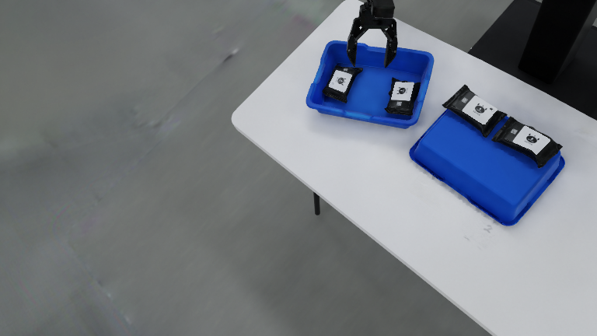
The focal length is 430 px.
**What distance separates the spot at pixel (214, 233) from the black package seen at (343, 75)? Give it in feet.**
~3.6 feet

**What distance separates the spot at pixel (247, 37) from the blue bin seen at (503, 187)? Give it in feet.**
~6.1 feet

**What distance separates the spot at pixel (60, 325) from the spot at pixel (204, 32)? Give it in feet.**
~5.7 feet

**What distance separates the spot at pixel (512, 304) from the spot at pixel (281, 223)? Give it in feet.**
~3.8 feet

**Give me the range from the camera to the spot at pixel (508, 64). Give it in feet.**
~5.8 feet

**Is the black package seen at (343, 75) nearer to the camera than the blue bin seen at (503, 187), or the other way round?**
the blue bin

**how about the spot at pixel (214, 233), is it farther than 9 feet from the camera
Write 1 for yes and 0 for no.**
0

